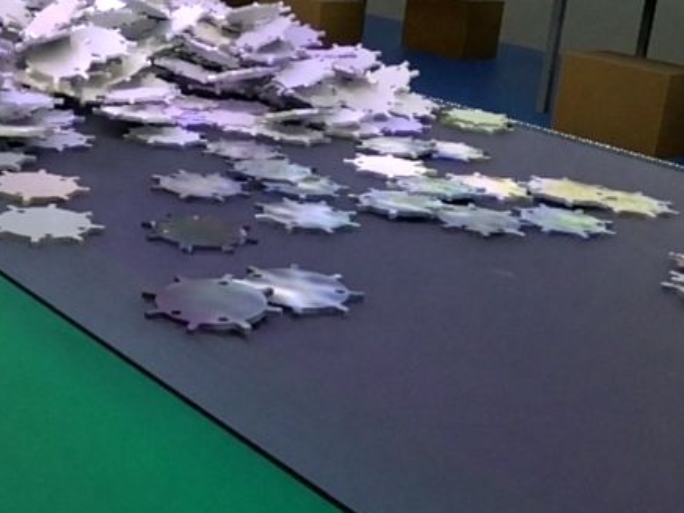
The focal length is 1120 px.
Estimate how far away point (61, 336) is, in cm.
32.5
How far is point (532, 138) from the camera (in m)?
0.639
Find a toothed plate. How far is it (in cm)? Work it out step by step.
Pixel: (403, 207)
Endpoints: (348, 200), (453, 210)
Size in the image = sqrt((453 - 348)**2 + (210 - 200)**2) = 105 px
Actual size ~ 4.4 cm
Depth = focal length * actual size / size in the image = 1120 * 4.4 / 105 = 46.9 cm
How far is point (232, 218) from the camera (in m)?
0.443
